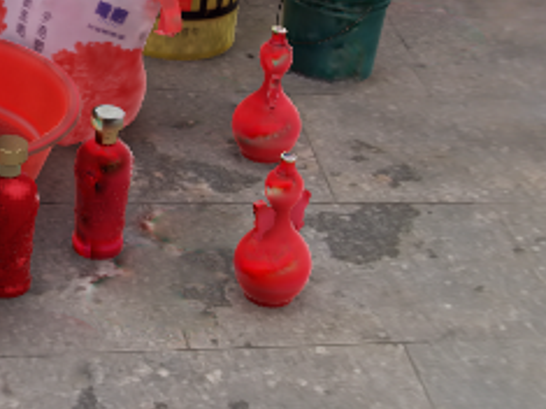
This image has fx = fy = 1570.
**Range to the green bucket at (345, 31)?
A) 4.9 metres B) 3.0 metres C) 1.8 metres D) 1.1 metres**
B)

**is the red gourd bottle at (275, 254) behind the spot at (433, 214) depth-wise
A) Yes B) No**
B)

**For this photo, is the spot at (514, 84) or the spot at (266, 226) closer to the camera?
A) the spot at (514, 84) B) the spot at (266, 226)**
B)

**Depth of the spot at (152, 354) from the viewer?
A) 2.2 metres B) 1.3 metres**
A)

